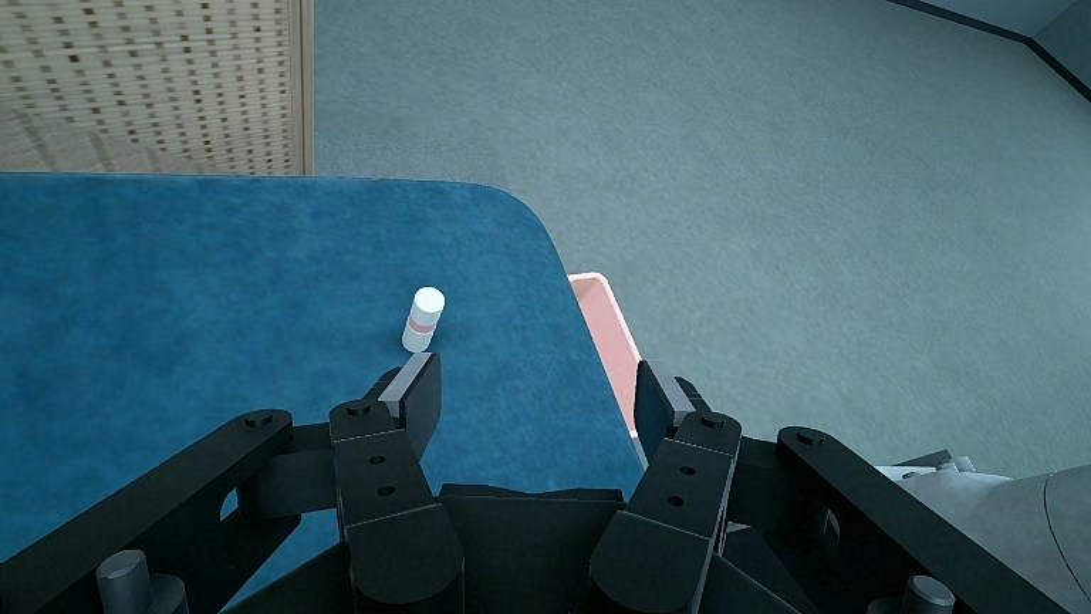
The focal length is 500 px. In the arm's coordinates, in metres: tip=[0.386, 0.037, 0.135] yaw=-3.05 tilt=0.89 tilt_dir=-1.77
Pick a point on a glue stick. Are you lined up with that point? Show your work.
Glue stick: pixel (419, 337)
Spot straight below the gripper: (421, 516)
Error right in the picture ~ -0.024 m
Error up in the picture ~ 0.112 m
Picture right, in the arm's axes = (cos(yaw), sin(yaw)) = (cos(-3.05), sin(-3.05)) = (-0.996, -0.091)
Picture up, in the arm's axes = (-sin(yaw), cos(yaw)) = (0.091, -0.996)
Move = error right * picture right + error up * picture up = -0.024 * (-0.996, -0.091) + 0.112 * (0.091, -0.996) = (0.034, -0.109) m
New position = tip + move = (0.386, 0.037) + (0.034, -0.109) = (0.420, -0.072) m
Length of the move = sqrt(0.034**2 + (-0.109)**2) = 0.114 m
Lined up (within 0.02 m)? 0.114 >= 0.02, so no
